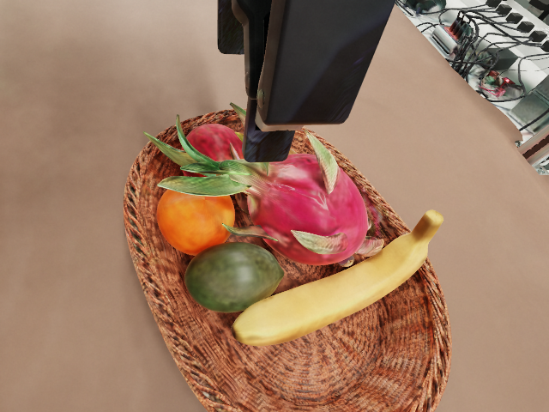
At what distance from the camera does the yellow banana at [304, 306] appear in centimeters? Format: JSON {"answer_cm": 24.0}
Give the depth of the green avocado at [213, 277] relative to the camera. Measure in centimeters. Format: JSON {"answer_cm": 22.5}
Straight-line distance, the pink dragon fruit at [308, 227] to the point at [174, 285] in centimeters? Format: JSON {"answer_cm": 12.4}
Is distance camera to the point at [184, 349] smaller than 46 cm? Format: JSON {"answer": true}
